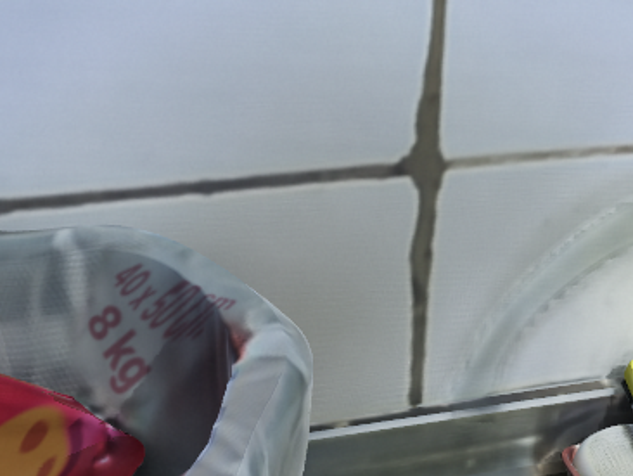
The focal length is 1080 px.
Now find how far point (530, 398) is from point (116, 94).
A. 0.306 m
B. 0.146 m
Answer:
A. 0.306 m
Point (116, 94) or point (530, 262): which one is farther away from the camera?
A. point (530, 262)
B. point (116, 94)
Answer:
A. point (530, 262)
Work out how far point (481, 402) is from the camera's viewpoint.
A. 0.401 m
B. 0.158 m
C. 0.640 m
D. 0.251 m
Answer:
C. 0.640 m
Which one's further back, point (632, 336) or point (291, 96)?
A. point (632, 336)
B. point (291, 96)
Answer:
A. point (632, 336)
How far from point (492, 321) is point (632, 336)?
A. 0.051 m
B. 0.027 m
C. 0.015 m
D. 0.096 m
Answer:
D. 0.096 m
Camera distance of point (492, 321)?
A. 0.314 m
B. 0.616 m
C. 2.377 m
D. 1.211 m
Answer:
B. 0.616 m
